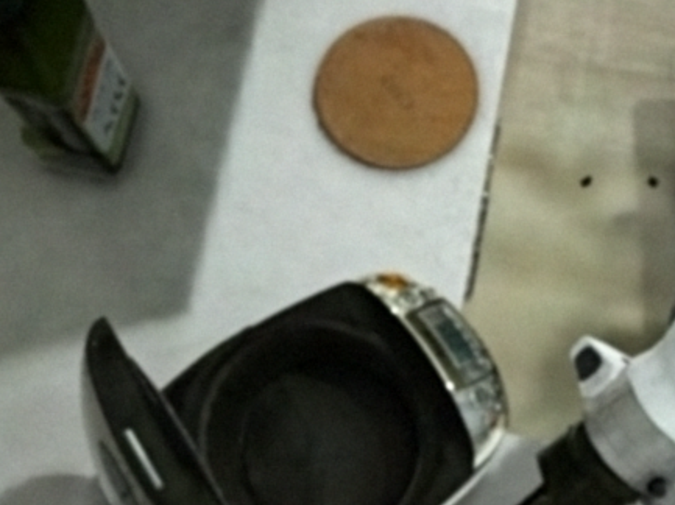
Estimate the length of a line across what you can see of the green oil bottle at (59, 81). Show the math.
True size ≈ 11.7 cm
Endpoints: (20, 118), (105, 40)
Size in the image = √((105 - 20)² + (118 - 40)²) = 115 px
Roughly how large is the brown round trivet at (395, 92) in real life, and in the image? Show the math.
True size ≈ 18.4 cm
Endpoints: (313, 92), (478, 92)
Size in the image = 478 - 313 = 165 px
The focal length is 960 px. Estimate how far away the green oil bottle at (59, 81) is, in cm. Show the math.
Distance from the camera = focal length · true size / size in the image = 960 · 11.7 / 115 = 97.7 cm
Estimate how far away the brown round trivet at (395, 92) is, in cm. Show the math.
Distance from the camera = focal length · true size / size in the image = 960 · 18.4 / 165 = 107.1 cm
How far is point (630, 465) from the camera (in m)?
0.654
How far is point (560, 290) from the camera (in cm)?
201.7
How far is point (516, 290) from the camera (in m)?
2.018
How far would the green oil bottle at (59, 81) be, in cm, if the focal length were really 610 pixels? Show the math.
Distance from the camera = focal length · true size / size in the image = 610 · 11.7 / 115 = 62.1 cm
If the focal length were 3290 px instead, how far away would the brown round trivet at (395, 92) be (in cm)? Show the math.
Distance from the camera = focal length · true size / size in the image = 3290 · 18.4 / 165 = 366.9 cm
